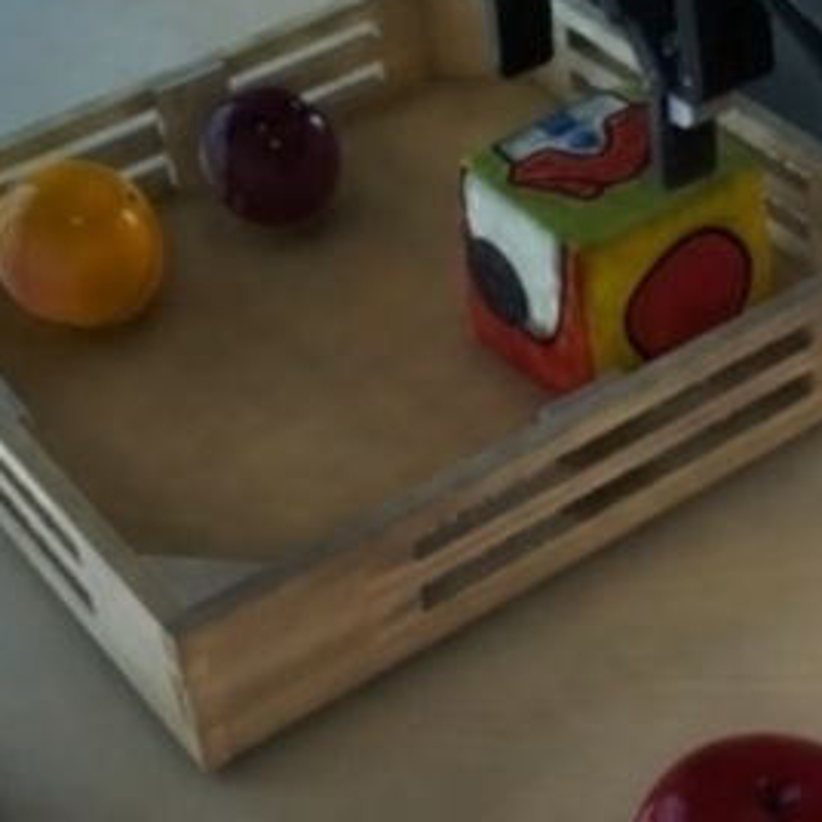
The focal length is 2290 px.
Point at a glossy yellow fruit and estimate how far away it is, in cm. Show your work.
Position in the image: (87, 246)
Endpoints: (75, 159), (75, 324)
Size in pixels = 324 - 159 = 165 px
Real size ~ 6.1 cm
Depth = focal length * real size / size in pixels = 2290 * 6.1 / 165 = 84.7 cm
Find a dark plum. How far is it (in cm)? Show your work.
Position in the image: (253, 133)
Endpoints: (220, 107), (324, 211)
Size in pixels = sqrt((324 - 220)**2 + (211 - 107)**2) = 147 px
Real size ~ 5.5 cm
Depth = focal length * real size / size in pixels = 2290 * 5.5 / 147 = 85.7 cm
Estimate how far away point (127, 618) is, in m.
0.673
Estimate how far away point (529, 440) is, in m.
0.700
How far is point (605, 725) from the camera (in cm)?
67.8
